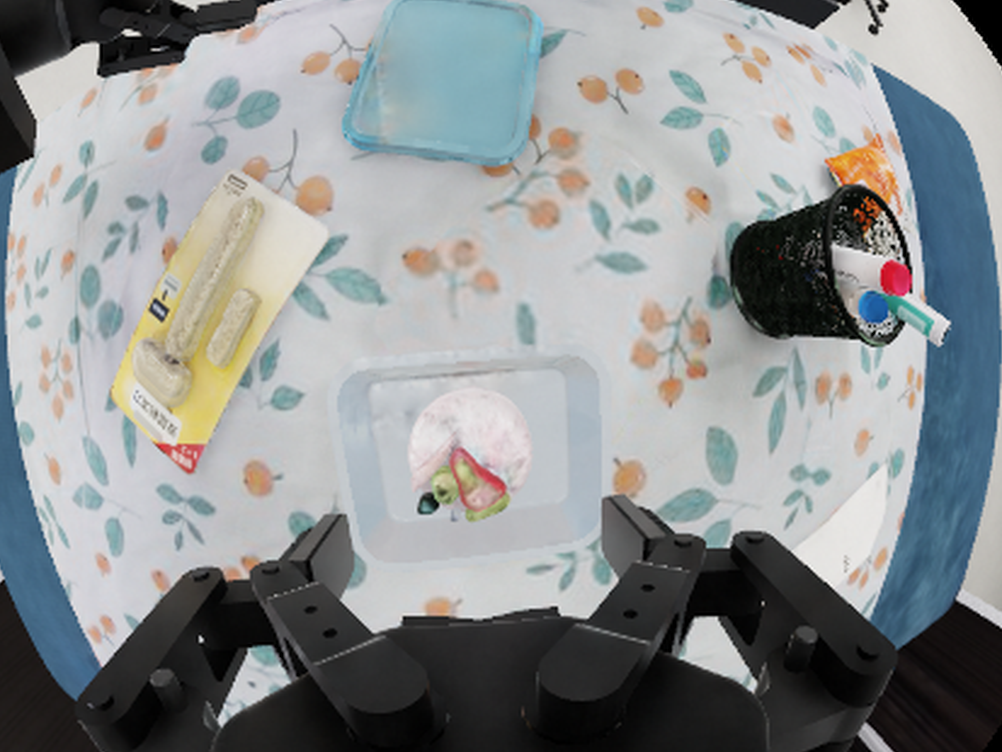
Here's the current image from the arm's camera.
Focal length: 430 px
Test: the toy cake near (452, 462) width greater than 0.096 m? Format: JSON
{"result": false}
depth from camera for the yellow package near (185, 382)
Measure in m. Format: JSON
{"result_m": 0.238}
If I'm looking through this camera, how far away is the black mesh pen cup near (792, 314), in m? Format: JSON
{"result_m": 0.199}
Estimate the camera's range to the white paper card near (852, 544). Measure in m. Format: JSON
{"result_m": 0.274}
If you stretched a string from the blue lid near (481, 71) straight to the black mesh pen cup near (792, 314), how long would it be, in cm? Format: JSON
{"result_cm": 24.4}
